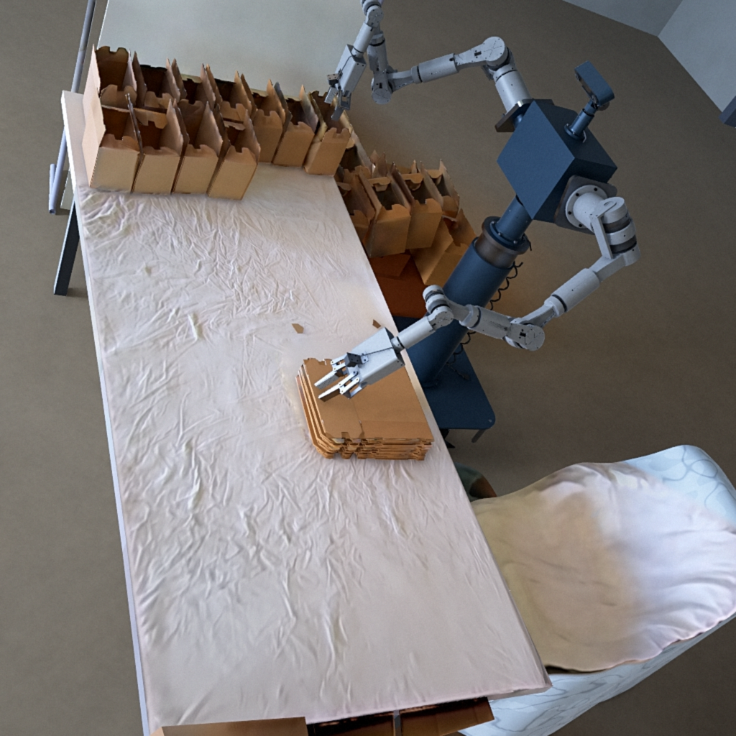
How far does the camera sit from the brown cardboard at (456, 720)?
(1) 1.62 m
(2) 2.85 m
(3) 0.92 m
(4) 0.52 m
1
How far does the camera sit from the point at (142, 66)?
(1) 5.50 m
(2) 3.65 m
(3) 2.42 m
3
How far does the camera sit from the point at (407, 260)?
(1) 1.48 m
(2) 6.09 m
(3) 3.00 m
3
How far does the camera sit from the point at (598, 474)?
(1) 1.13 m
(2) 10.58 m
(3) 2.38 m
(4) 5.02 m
3
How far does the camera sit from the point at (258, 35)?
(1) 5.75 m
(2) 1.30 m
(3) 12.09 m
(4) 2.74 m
4
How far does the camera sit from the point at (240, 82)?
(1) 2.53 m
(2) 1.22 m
1
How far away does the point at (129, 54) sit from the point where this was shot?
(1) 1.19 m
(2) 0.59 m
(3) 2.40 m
3
